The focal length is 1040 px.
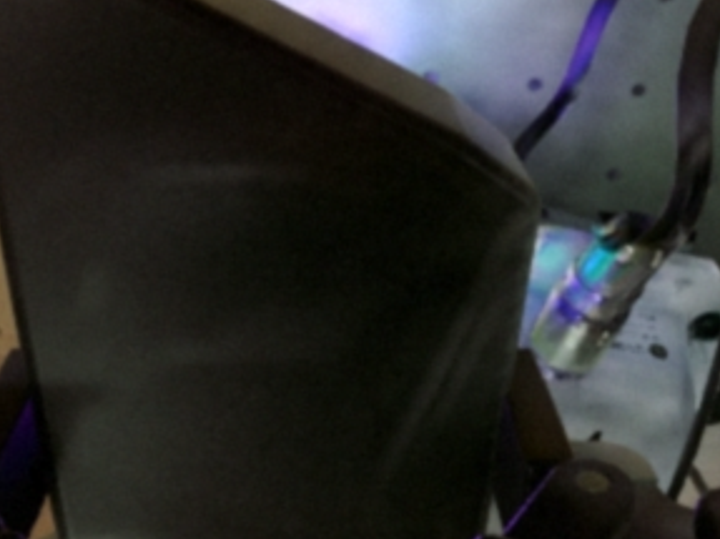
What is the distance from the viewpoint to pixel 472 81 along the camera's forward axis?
1.304 feet

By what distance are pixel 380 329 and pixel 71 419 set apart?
51 mm

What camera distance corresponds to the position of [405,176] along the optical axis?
0.149m

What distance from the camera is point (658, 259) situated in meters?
0.307

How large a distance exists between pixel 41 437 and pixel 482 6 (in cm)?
26.2

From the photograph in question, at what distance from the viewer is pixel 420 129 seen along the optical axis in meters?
0.146

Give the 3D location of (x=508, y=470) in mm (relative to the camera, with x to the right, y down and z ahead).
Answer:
(23, 31, 164)

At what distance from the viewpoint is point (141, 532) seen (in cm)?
17.4

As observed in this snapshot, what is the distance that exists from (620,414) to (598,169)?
0.108 metres

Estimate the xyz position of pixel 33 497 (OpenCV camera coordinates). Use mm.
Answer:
(-52, 36, 166)

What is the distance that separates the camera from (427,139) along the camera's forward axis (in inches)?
5.77

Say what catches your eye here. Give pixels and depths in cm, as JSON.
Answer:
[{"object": "dark angular block", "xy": [176, 129], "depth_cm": 14.4}]

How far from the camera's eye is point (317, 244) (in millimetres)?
153

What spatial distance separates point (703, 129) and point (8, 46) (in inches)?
8.25

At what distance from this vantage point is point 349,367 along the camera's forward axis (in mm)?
162
